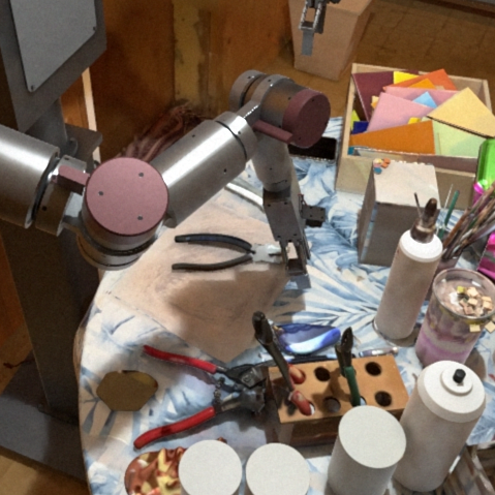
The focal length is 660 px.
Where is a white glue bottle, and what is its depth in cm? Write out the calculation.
Location: (401, 319)
Edges: (392, 261), (433, 275)
Apparent span = sqrt((433 - 392)**2 + (275 - 261)**2) = 43 px
True span ~ 5.8 cm
Depth = focal length * true span / apparent span = 660 * 5.8 / 43 = 89.0 cm
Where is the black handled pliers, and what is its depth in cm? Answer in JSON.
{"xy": [274, 249], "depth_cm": 112.6}
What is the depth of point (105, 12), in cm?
206.4
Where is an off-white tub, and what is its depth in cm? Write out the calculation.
Location: (372, 465)
Edges: (334, 446), (396, 466)
Apparent span = sqrt((396 - 334)**2 + (466 - 446)**2) = 65 px
True span ~ 7.5 cm
Depth = focal length * true span / apparent span = 660 * 7.5 / 65 = 76.2 cm
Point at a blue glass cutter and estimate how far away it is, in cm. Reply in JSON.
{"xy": [331, 335], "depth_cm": 100.4}
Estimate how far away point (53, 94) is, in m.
1.023
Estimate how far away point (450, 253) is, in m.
1.006
